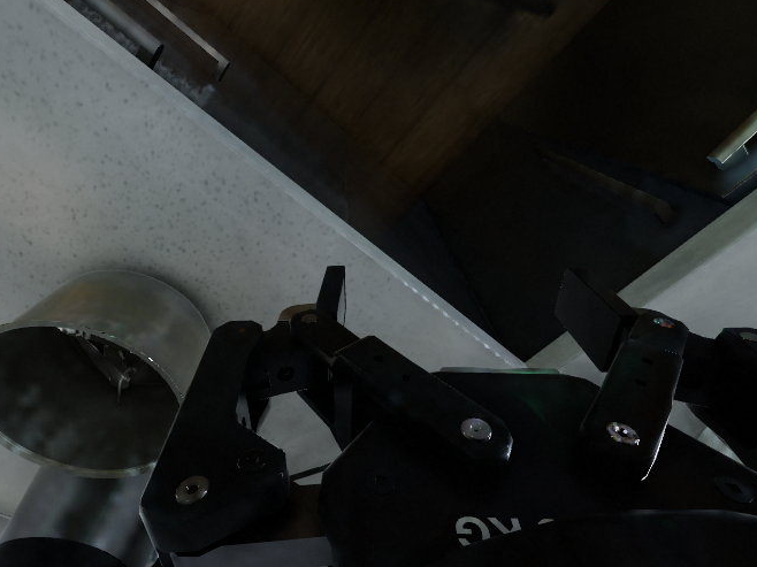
The straight-line distance between the gripper tips and the spot at (130, 482) is forty centimetres.
The straight-line distance between the gripper tips and the utensils at pixel (114, 368) is thirty-eight centimetres.
The straight-line distance between the gripper tips and the spot at (556, 341) is thirty-seven centimetres.
